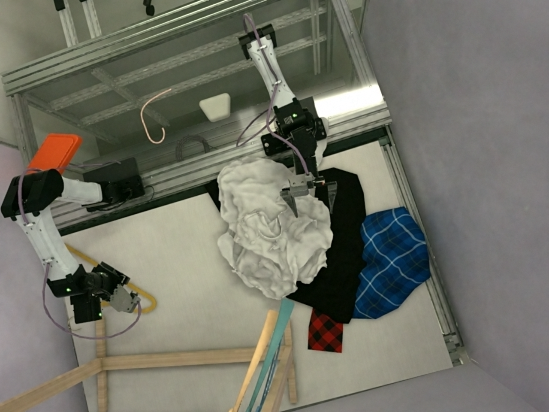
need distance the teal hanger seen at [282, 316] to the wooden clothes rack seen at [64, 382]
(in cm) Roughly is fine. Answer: 67 cm
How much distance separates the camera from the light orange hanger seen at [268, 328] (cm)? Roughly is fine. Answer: 87 cm
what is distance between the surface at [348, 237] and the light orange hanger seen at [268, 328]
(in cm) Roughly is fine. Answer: 46 cm
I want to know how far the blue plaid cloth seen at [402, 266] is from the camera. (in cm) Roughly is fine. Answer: 121 cm
